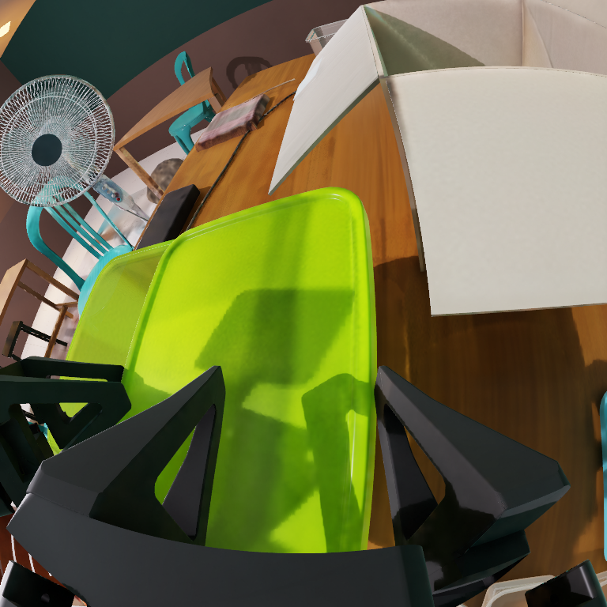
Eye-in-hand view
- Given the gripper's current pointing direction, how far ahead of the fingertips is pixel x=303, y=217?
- Approximately 9.3cm.
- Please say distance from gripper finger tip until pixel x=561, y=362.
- Approximately 21.7cm.
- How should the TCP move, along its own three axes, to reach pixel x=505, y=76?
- 9.7cm right, 13.0cm up and 4.6cm forward.
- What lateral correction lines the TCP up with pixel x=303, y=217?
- 0.2cm right.
